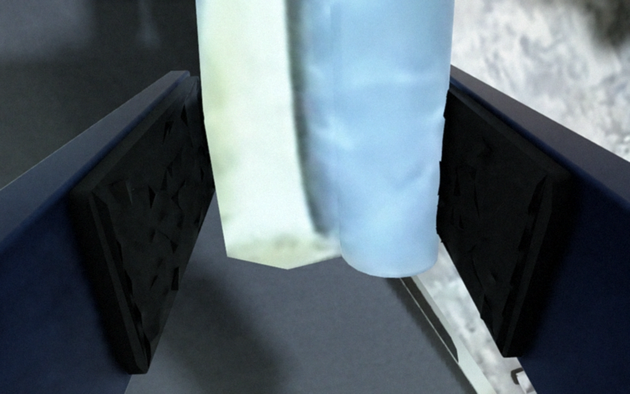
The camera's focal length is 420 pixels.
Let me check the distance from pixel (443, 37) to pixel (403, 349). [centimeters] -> Estimated: 31.1 cm.
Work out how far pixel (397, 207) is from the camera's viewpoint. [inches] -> Around 2.8 in.
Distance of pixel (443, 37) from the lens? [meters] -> Looks like 0.063 m.
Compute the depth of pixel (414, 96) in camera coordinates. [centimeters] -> Estimated at 6.5 cm.
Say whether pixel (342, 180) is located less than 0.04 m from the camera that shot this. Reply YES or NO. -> NO.
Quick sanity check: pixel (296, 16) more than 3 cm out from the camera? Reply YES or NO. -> YES.
